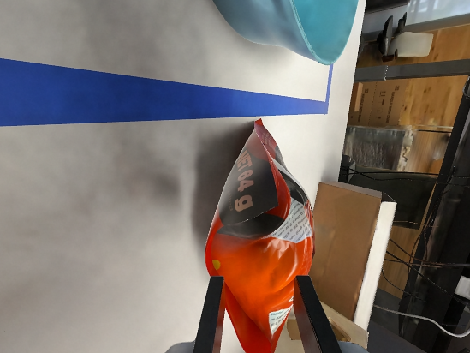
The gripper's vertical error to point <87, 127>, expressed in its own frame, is 0.08 m up.
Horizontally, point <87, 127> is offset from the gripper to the left.
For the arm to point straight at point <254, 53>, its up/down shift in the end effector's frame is 0.14 m up.
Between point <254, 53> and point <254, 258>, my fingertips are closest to point <254, 258>.
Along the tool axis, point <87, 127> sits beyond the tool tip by 0.01 m.
